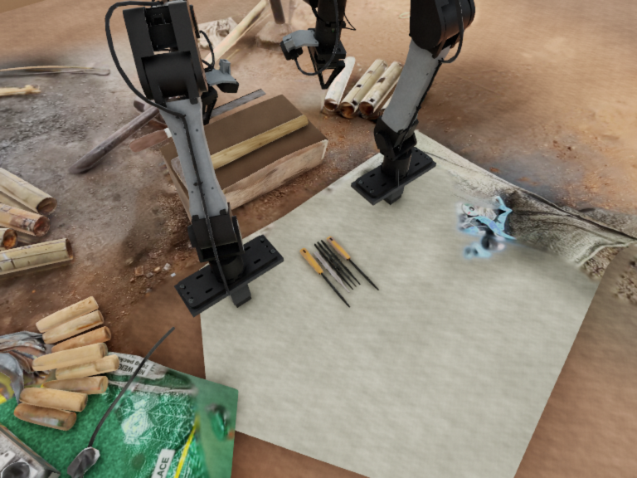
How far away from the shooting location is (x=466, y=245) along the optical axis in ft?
2.924

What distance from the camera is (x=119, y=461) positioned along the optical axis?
0.687m

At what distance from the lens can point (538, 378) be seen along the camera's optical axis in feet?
2.303

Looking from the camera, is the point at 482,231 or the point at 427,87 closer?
the point at 427,87

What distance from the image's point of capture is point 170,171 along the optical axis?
1003mm

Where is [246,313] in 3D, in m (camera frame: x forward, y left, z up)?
(0.862, 0.157, -0.162)

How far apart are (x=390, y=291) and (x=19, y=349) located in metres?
0.781

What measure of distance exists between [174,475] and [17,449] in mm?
254

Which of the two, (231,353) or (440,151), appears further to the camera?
(440,151)

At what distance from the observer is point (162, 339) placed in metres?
0.816

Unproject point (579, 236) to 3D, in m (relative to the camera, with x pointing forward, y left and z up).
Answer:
(0.830, -0.548, 0.006)

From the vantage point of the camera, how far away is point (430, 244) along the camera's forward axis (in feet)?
3.004

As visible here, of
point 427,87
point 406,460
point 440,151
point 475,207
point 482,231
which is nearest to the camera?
point 406,460

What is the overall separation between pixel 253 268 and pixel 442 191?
1.764ft

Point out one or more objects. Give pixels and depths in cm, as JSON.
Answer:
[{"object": "hollow tube", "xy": [21, 192], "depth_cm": 100.7}, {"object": "grey mat", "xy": [425, 360], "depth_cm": 75.4}, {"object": "brown block", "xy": [269, 168], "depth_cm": 100.1}, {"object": "wooden handle", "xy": [44, 364], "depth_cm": 74.3}]

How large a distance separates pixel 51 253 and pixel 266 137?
1.900 ft

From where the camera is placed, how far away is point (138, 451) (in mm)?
699

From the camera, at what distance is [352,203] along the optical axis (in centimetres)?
104.2
